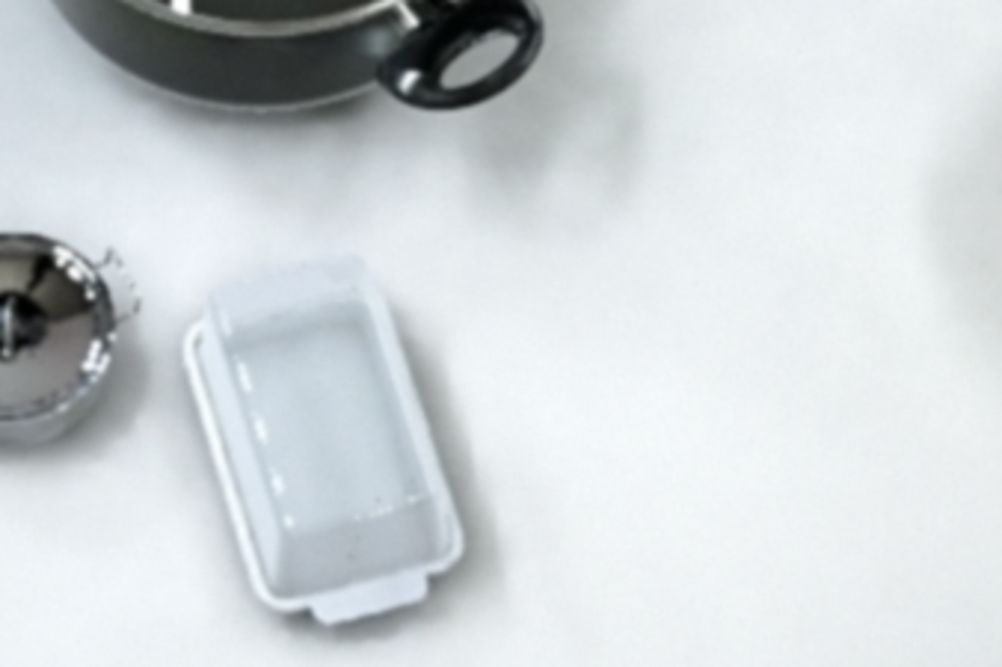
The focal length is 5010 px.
(1) how long the plastic container @ (303, 386) is? Tell me briefly.
Solution: 15cm, roughly.
(2) what depth is the black pot @ (197, 69) at
Tell me briefly.
Solution: Somewhere near 242cm.
(3) How far does the black pot @ (197, 69) sit from the plastic container @ (303, 386)? Tell me briefly.
Solution: roughly 19cm
